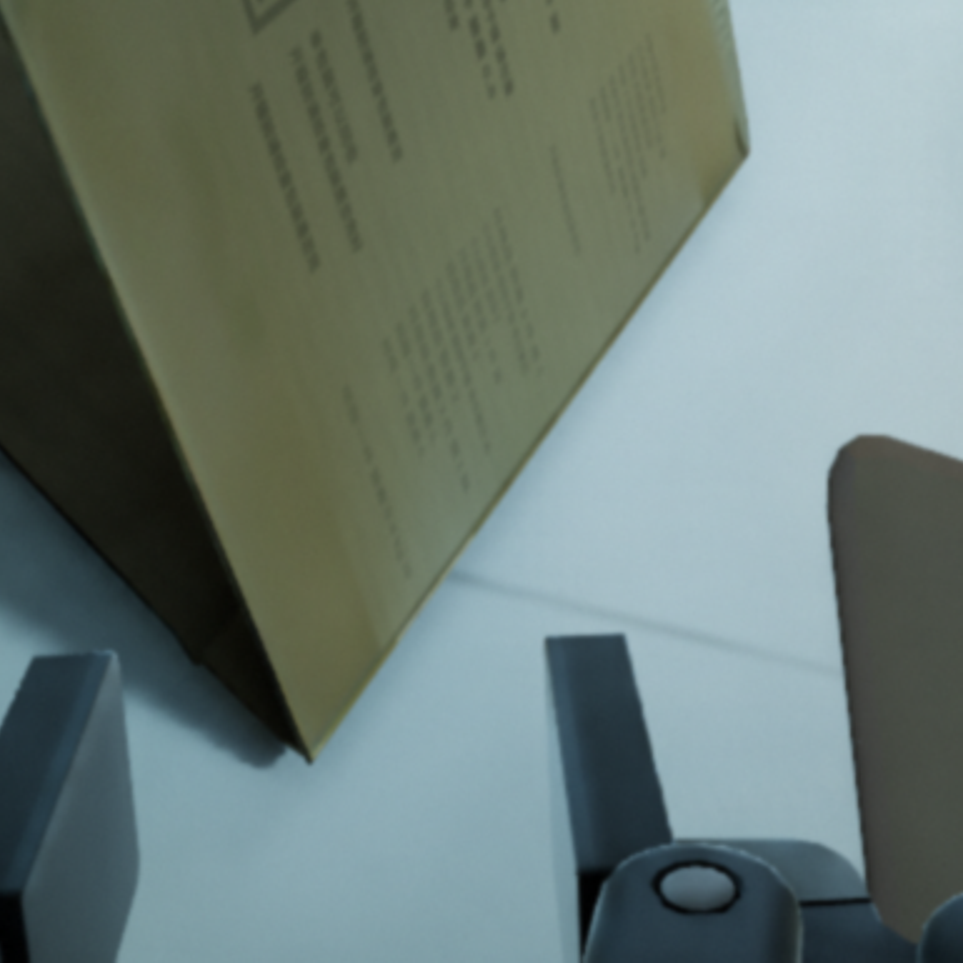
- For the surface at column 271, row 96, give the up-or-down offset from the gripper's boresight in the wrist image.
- up 0.014 metres
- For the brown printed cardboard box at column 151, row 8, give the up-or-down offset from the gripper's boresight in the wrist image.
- up 0.035 metres
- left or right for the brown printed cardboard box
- left
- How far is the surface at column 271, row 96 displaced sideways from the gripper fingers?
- left 0.026 metres
